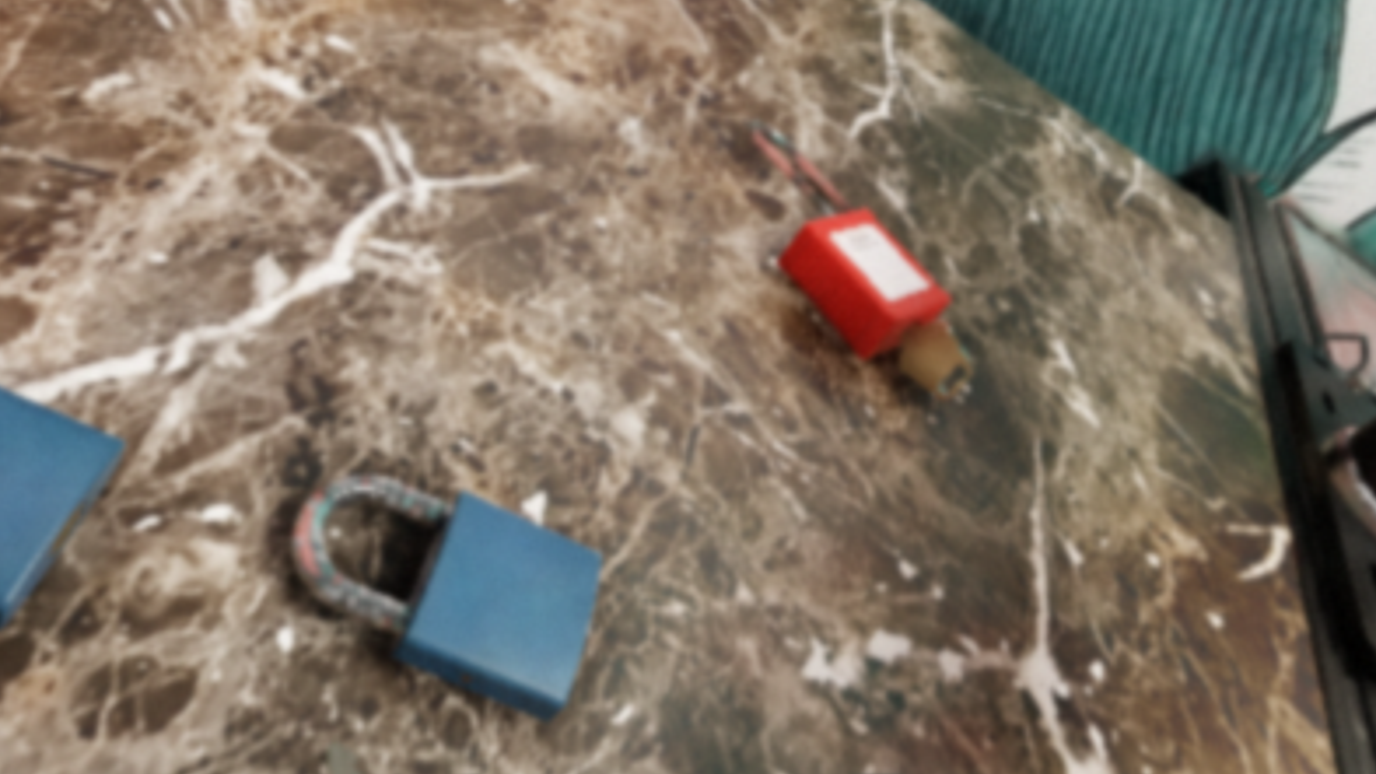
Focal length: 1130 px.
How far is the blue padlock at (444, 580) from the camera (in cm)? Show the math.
True size ≈ 6.1 cm
Opposite edges: (298, 518), (584, 640)
Size in the image = sqrt((584 - 298)^2 + (640 - 518)^2) = 311 px
Depth = focal length * true size / size in the image = 1130 * 6.1 / 311 = 22.2 cm
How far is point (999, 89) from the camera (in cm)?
61.2
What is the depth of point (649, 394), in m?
0.31
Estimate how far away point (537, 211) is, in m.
0.34
